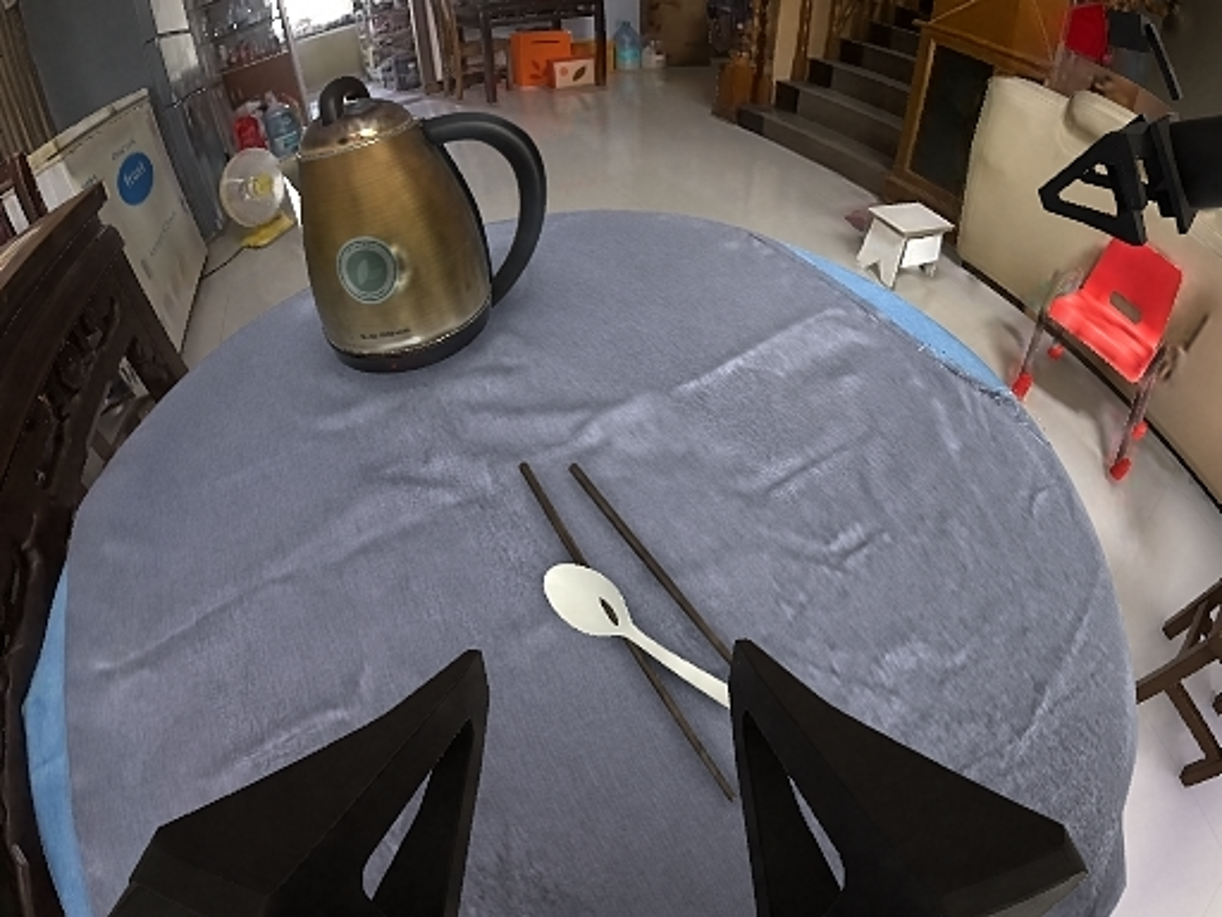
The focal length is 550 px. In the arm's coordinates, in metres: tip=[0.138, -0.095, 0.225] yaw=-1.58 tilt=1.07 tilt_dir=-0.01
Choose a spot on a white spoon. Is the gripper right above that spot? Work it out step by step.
White spoon: pixel (571, 579)
Going straight down, the gripper lands at: (616, 771)
Gap right in the picture ≈ -0.026 m
Gap up in the picture ≈ 0.108 m
Picture right, in the arm's axes = (cos(yaw), sin(yaw)) = (cos(-1.58), sin(-1.58)) = (-0.009, -1.000)
Picture up, in the arm's axes = (-sin(yaw), cos(yaw)) = (1.000, -0.009)
Move = gap right × picture right + gap up × picture up = -0.026 × (-0.009, -1.000) + 0.108 × (1.000, -0.009) = (0.108, 0.025) m
New position = tip + move = (0.138, -0.095) + (0.108, 0.025) = (0.246, -0.070) m
Distance to move = √(0.108² + 0.025²) = 0.111 m
Lined up (within 0.02 m)? 0.111 ≥ 0.02, so no
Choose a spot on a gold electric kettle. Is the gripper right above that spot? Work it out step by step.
Gold electric kettle: pixel (437, 285)
Going straight down, the gripper lands at: (616, 771)
Gap right in the picture ≈ -0.137 m
Gap up in the picture ≈ 0.320 m
Picture right, in the arm's axes = (cos(yaw), sin(yaw)) = (cos(-1.58), sin(-1.58)) = (-0.009, -1.000)
Picture up, in the arm's axes = (-sin(yaw), cos(yaw)) = (1.000, -0.009)
Move = gap right × picture right + gap up × picture up = -0.137 × (-0.009, -1.000) + 0.320 × (1.000, -0.009) = (0.321, 0.134) m
New position = tip + move = (0.138, -0.095) + (0.321, 0.134) = (0.459, 0.039) m
Distance to move = √(0.321² + 0.134²) = 0.348 m
Lined up (within 0.02 m)? 0.348 ≥ 0.02, so no
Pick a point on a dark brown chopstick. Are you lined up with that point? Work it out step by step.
Dark brown chopstick: pixel (726, 655)
Going straight down, the gripper lands at: (616, 771)
Gap right in the picture ≈ 0.059 m
Gap up in the picture ≈ 0.062 m
Picture right, in the arm's axes = (cos(yaw), sin(yaw)) = (cos(-1.58), sin(-1.58)) = (-0.009, -1.000)
Picture up, in the arm's axes = (-sin(yaw), cos(yaw)) = (1.000, -0.009)
Move = gap right × picture right + gap up × picture up = 0.059 × (-0.009, -1.000) + 0.062 × (1.000, -0.009) = (0.061, -0.060) m
New position = tip + move = (0.138, -0.095) + (0.061, -0.060) = (0.199, -0.155) m
Distance to move = √(0.061² + (-0.060)²) = 0.086 m
Lined up (within 0.02 m)? 0.086 ≥ 0.02, so no
